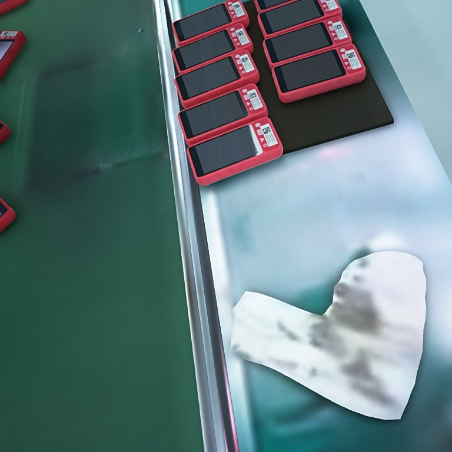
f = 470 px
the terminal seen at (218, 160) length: 4.7in
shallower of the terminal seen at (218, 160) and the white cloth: the white cloth
